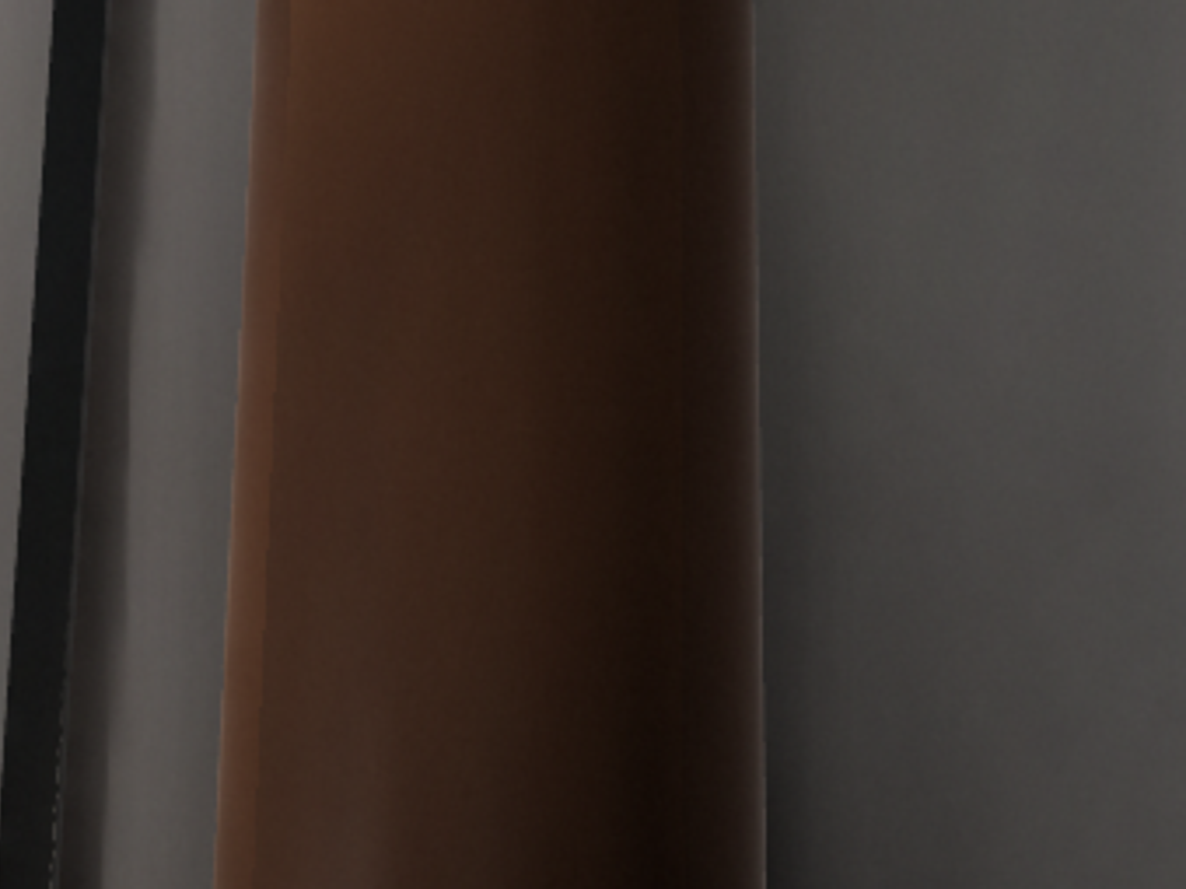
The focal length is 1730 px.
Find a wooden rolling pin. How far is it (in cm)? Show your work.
Position in the image: (432, 180)
Edges: (227, 612), (762, 612)
Size in pixels = 762 - 227 = 535 px
Real size ~ 3.8 cm
Distance from the camera = focal length * real size / size in pixels = 1730 * 3.8 / 535 = 12.3 cm
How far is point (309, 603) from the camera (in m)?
0.12
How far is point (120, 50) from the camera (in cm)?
16.4
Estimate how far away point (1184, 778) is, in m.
0.15
